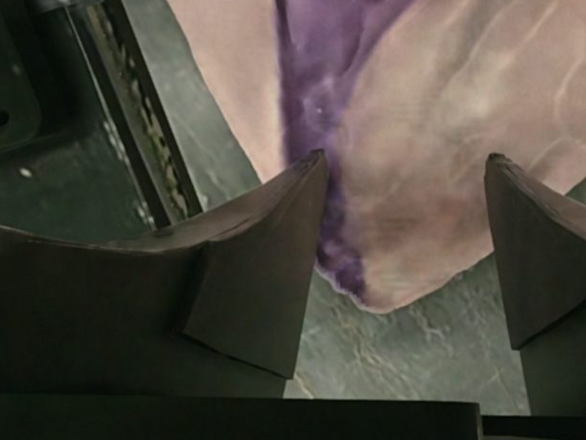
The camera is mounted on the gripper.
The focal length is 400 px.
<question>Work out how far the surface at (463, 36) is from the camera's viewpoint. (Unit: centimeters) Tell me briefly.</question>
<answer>The surface at (463, 36) sits about 13.0 centimetres away.</answer>
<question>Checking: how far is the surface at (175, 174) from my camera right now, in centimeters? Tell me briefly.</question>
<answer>About 21.2 centimetres from the camera.</answer>
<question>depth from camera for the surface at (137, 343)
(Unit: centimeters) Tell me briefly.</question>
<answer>The surface at (137, 343) sits about 6.1 centimetres away.</answer>
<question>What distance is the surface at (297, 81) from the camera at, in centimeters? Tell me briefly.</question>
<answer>Close to 14.8 centimetres.</answer>
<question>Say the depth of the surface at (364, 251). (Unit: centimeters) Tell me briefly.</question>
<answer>It's roughly 16.0 centimetres from the lens.</answer>
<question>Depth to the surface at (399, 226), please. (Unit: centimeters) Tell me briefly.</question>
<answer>I'd say 15.4 centimetres.</answer>
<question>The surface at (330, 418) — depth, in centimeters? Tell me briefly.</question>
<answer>Roughly 2.7 centimetres from the viewpoint.</answer>
